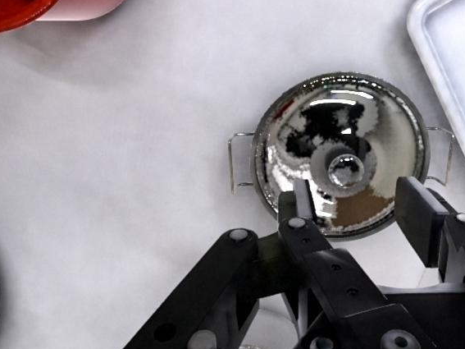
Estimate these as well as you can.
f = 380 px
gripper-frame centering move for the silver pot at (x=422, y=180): Right 5.0 cm; down 1.1 cm.
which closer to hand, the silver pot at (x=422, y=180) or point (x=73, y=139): The silver pot at (x=422, y=180).
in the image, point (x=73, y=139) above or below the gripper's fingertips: Above.
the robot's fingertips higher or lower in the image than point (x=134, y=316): Higher.
